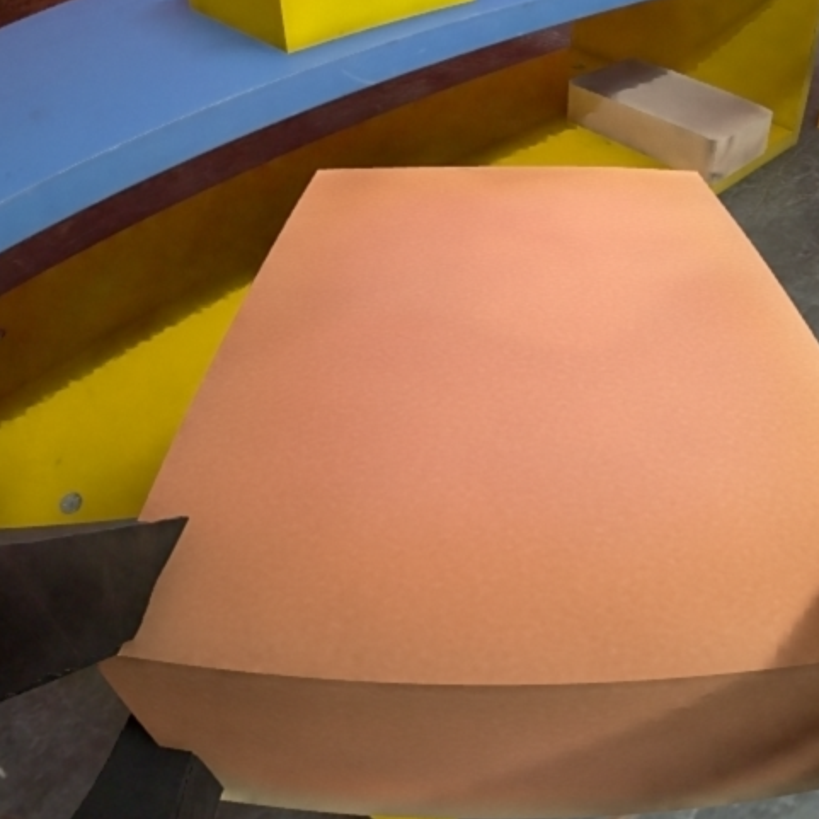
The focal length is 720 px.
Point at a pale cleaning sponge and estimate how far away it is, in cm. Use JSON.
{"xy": [693, 111], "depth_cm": 39.7}
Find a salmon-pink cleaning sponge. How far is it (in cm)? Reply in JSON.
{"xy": [601, 612], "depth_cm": 5.1}
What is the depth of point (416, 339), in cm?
8.1
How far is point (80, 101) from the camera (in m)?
0.174
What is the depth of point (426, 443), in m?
0.066
